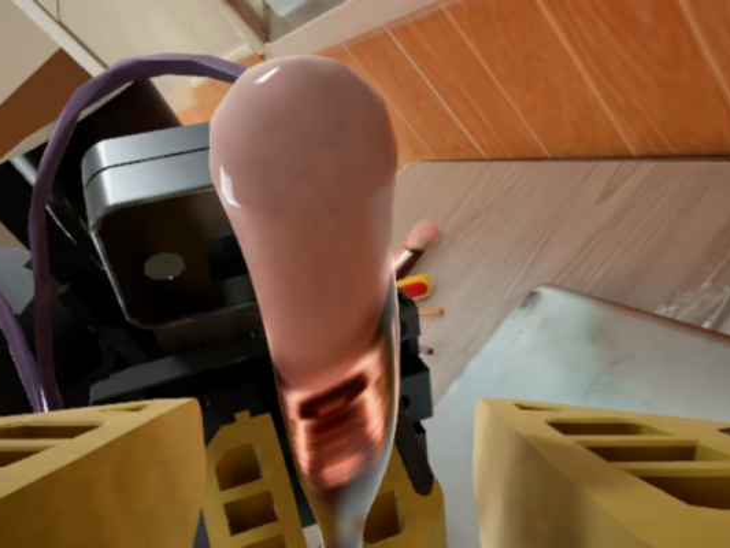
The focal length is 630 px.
Prompt: Need to know the nearer one: the point at (126, 433) or the point at (695, 404). Format: JSON
Response: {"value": "point at (126, 433)"}

Prompt: Need to know the nearer one: the point at (7, 265) or the makeup brush at (340, 404). Format: JSON
Response: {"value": "makeup brush at (340, 404)"}

Prompt: Need to know the nearer one: the point at (325, 296) or the point at (411, 406). Format: JSON
Response: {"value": "point at (325, 296)"}

Prompt: Need to know the nearer one: the point at (504, 330) or the point at (475, 533). Format: JSON
Response: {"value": "point at (475, 533)"}

